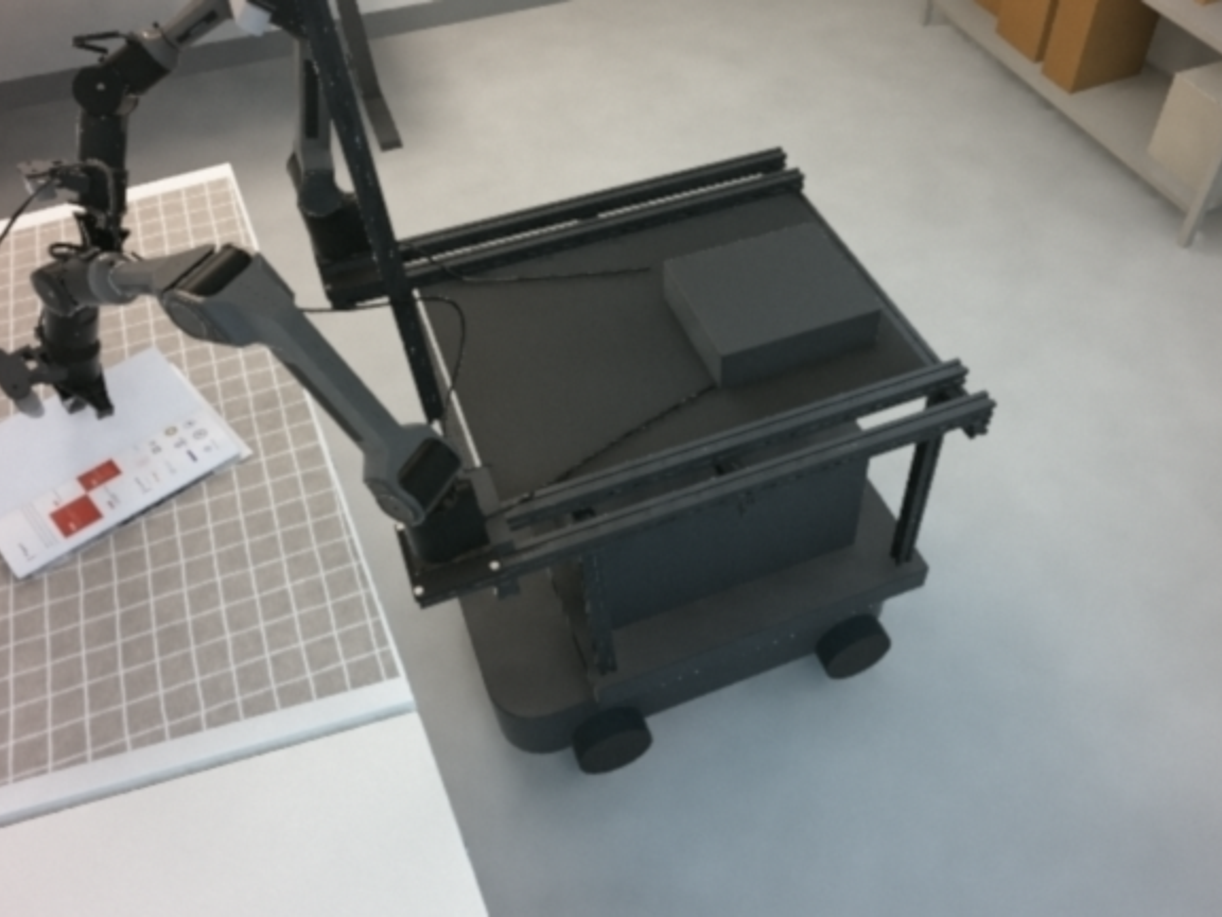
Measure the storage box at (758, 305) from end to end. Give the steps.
Physical size ~ 27.4 cm
Edge pixels: (683, 328), (856, 276)
Apparent size = sqrt((856 - 683)**2 + (328 - 276)**2) = 181 px
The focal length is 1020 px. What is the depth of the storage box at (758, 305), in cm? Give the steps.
Distance = focal length * physical size / apparent size = 1020 * 27.4 / 181 = 154.4 cm
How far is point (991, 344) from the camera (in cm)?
259.3
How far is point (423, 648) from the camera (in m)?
2.030
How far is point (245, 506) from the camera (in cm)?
131.5
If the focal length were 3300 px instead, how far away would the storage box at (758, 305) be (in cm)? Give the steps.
Distance = focal length * physical size / apparent size = 3300 * 27.4 / 181 = 499.6 cm
